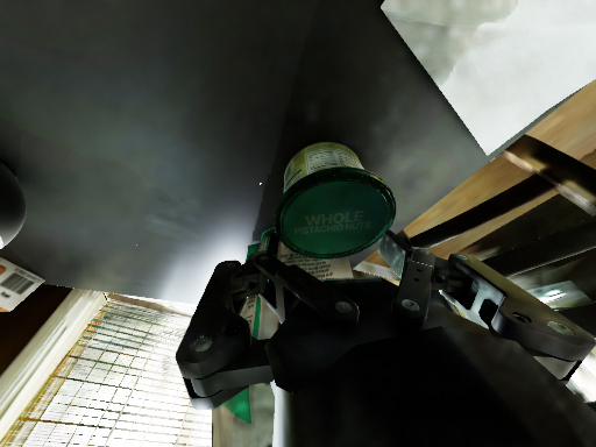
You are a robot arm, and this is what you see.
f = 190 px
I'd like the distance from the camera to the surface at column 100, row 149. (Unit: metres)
Approximately 0.177 metres
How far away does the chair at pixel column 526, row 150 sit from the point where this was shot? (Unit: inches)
Approximately 17.9 inches
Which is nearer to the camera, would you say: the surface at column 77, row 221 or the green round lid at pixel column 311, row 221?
The green round lid at pixel column 311, row 221
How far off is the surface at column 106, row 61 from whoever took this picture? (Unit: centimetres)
Approximately 13.3 centimetres
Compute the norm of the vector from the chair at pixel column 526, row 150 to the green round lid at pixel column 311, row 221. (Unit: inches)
Approximately 25.3 inches
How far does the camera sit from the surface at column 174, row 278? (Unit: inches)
Approximately 13.6 inches
